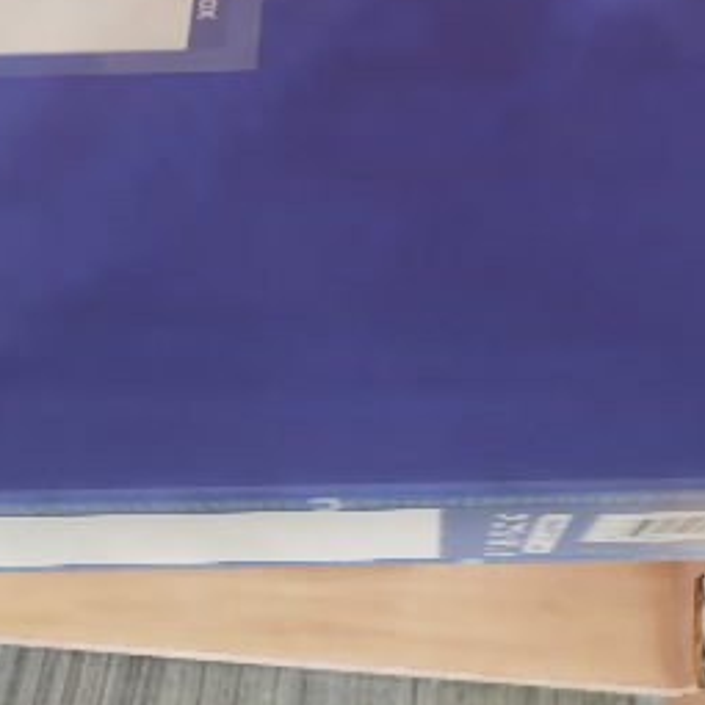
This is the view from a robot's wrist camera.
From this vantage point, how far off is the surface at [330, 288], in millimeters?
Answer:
Around 99 mm.
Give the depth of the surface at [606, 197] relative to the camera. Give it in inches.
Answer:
Around 4 in.
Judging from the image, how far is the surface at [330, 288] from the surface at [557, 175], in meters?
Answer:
Around 0.04 m.
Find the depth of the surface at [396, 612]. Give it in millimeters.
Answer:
Around 529 mm.
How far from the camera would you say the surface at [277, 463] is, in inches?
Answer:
Around 3 in.
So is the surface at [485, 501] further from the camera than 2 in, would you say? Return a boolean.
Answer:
True
